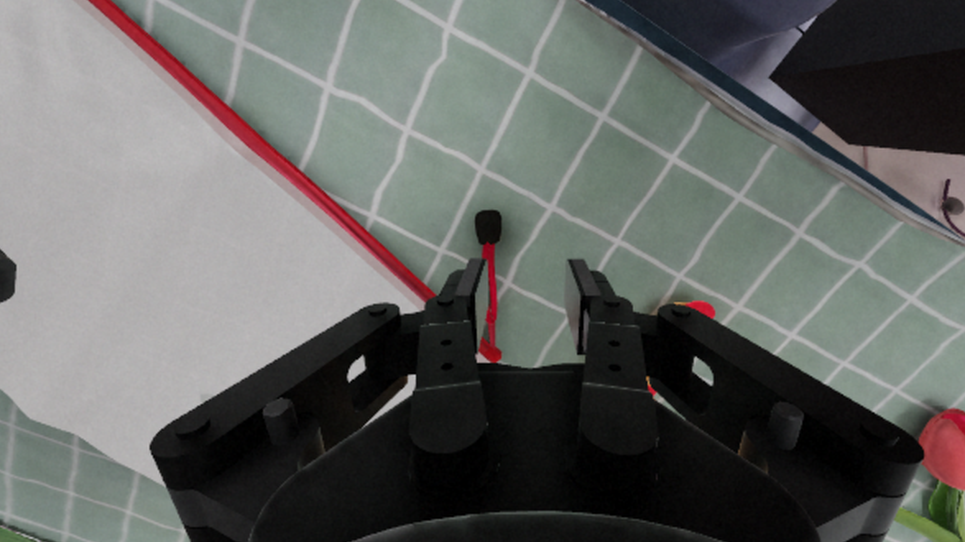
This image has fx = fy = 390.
Prompt: how do i move the hand so it points straight at the point at (816, 61), left/right and up/down
Options: 29.5 cm right, 11.4 cm down | 29.5 cm left, 11.4 cm up | 29.5 cm left, 11.4 cm down | 29.5 cm right, 11.4 cm up
Response: 29.5 cm right, 11.4 cm up

Prompt: how do i move the hand so it points straight at the tulip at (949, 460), left/right and up/down
Options: 23.6 cm left, 11.6 cm down | 23.6 cm right, 11.6 cm up | 23.6 cm right, 11.6 cm down | 23.6 cm left, 11.6 cm up
Response: 23.6 cm right, 11.6 cm down

Prompt: how do i move the hand so it points straight at the point at (696, 84), left/right and up/down
Options: 7.4 cm left, 7.6 cm down | 7.4 cm right, 7.6 cm down | 7.4 cm left, 7.6 cm up | 7.4 cm right, 7.6 cm up
Response: 7.4 cm right, 7.6 cm up

Prompt: how do i move the hand so it points straight at the point at (934, 48), left/right and up/down
Options: 29.1 cm left, 10.8 cm up | 29.1 cm right, 10.8 cm up | 29.1 cm left, 10.8 cm down | 29.1 cm right, 10.8 cm down
Response: 29.1 cm right, 10.8 cm up

Prompt: How far ahead, along the approach direction, is the tulip from the gripper fingers?
Options: 0.6 cm | 1.2 cm | 2.4 cm
Response: 2.4 cm

Prompt: How far ahead of the fingertips, along the approach axis, is the point at (696, 84)?
Options: 4.6 cm | 2.6 cm
Response: 4.6 cm

Prompt: What's the z-distance of the point at (934, 48) from the camera?
Options: 7.9 cm | 27.8 cm | 12.0 cm | 18.3 cm
Response: 27.8 cm

Prompt: How far is the point at (816, 61) from where the picture was taken?
Options: 79.3 cm | 39.5 cm
Response: 39.5 cm

